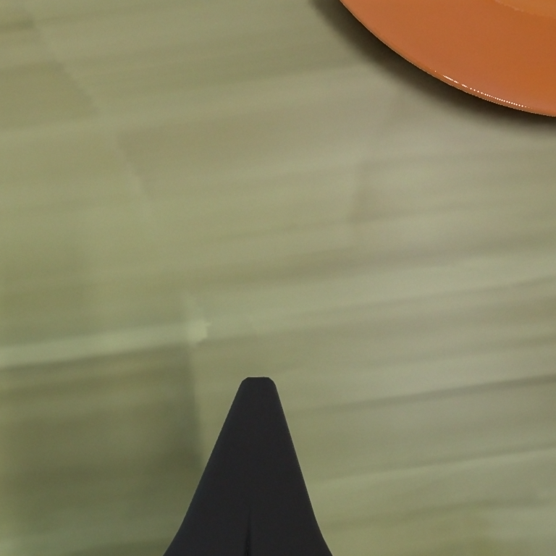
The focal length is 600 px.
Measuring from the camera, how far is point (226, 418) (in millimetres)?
86

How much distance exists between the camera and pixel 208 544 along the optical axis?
64 mm

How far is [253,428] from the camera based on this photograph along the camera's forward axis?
8.3 centimetres

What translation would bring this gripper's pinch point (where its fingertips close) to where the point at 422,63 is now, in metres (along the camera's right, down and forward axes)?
(0.049, -0.088, 0.090)

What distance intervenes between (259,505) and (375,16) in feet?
0.55

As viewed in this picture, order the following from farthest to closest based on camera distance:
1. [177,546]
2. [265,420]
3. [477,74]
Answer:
1. [477,74]
2. [265,420]
3. [177,546]

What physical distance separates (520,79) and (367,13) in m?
0.05

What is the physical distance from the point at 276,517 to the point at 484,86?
0.17 meters

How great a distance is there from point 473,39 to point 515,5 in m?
0.02

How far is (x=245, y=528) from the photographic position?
0.07 m

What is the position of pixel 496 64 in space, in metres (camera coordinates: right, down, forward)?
(0.070, -0.068, 0.193)

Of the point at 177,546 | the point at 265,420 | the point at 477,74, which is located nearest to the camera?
the point at 177,546

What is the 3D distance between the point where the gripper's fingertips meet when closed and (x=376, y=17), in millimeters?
142

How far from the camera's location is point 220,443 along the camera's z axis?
3.15 inches

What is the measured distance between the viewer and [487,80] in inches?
7.55

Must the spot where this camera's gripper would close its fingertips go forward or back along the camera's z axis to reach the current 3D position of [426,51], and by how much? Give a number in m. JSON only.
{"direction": "forward", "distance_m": 0.091}

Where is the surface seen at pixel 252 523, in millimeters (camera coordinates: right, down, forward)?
(-3, 27, 67)

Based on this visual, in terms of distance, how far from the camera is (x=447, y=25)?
0.20m

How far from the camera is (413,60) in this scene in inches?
7.55

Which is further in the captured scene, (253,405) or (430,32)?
(430,32)

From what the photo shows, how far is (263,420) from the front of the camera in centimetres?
8.5

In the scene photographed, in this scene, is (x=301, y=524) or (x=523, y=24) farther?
(x=523, y=24)

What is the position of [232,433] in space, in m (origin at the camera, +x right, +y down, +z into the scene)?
(-0.006, 0.021, 0.082)
